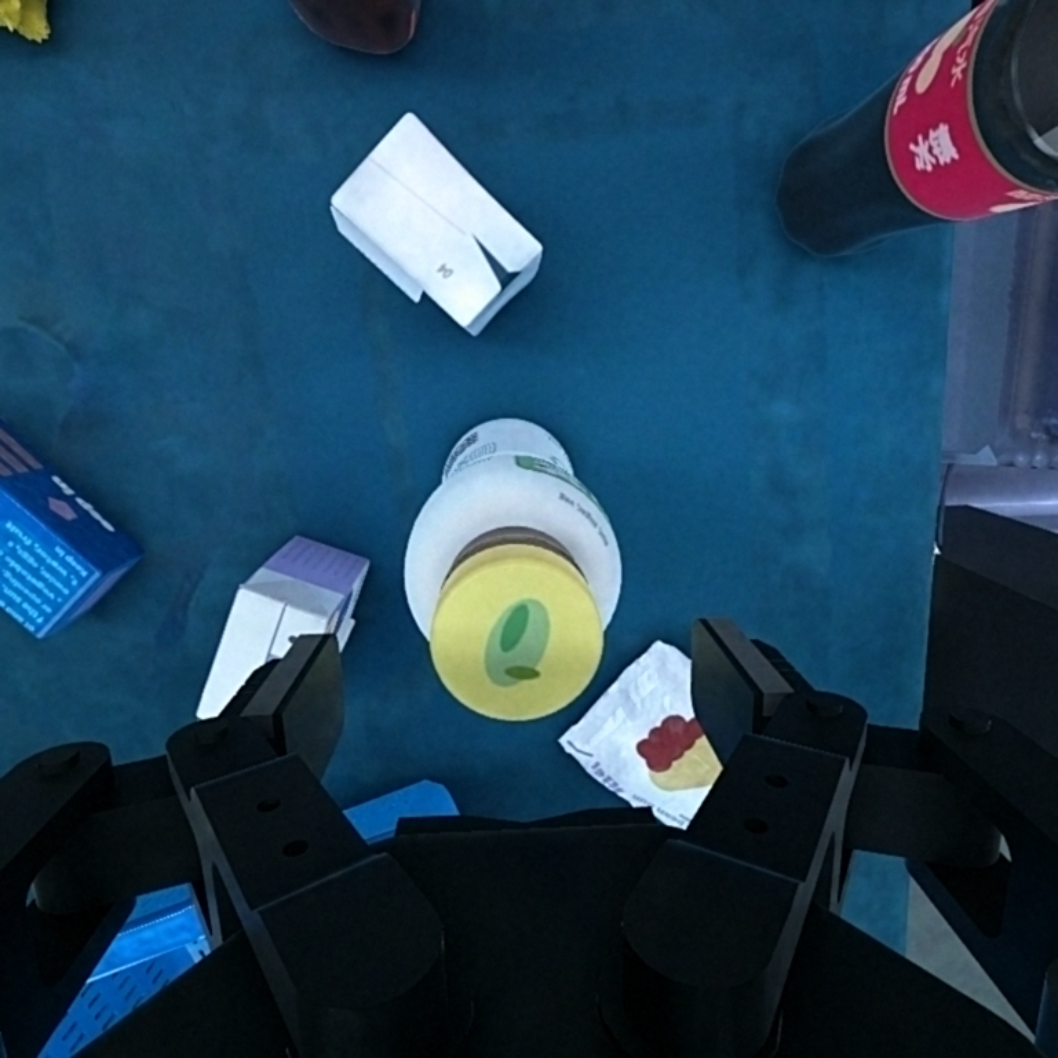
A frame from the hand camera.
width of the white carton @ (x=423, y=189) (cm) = 4.4
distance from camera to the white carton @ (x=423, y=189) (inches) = 9.7
